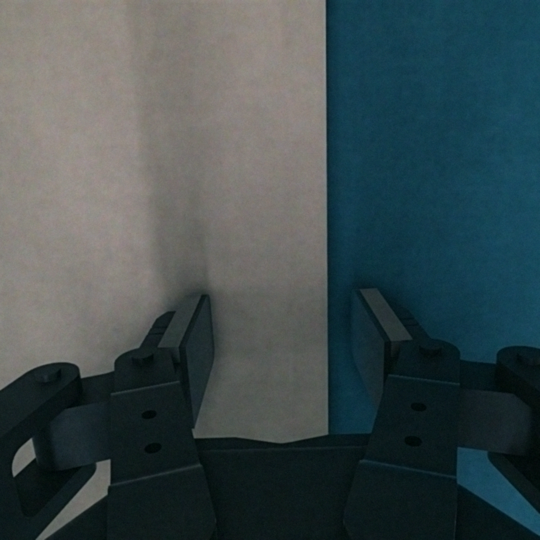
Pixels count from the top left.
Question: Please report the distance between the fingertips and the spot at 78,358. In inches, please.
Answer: 2.6

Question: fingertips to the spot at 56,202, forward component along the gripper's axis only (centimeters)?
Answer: 0.7

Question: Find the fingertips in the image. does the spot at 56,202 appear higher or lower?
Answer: higher

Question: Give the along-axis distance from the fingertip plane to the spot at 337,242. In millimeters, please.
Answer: 6

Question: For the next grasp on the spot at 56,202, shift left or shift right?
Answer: left

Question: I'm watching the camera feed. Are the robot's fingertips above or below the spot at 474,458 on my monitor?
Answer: above

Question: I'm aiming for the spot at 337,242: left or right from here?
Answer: right

